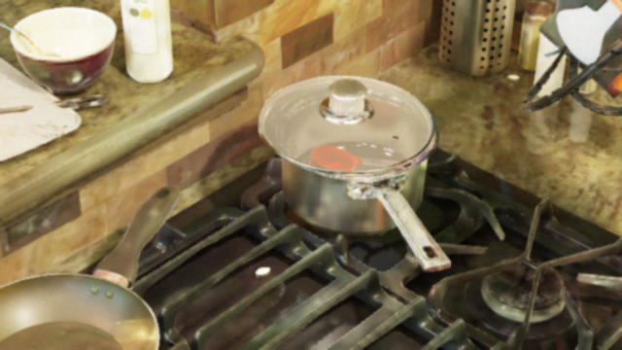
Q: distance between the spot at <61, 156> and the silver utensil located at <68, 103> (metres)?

0.09m

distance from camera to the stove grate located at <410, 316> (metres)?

1.32m

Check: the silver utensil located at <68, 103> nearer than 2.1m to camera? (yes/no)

yes

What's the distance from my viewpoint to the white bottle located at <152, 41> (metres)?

1.41m

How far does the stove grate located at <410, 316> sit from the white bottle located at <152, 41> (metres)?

0.41m

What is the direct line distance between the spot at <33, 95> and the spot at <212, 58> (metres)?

0.21m

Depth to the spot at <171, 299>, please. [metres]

1.40m

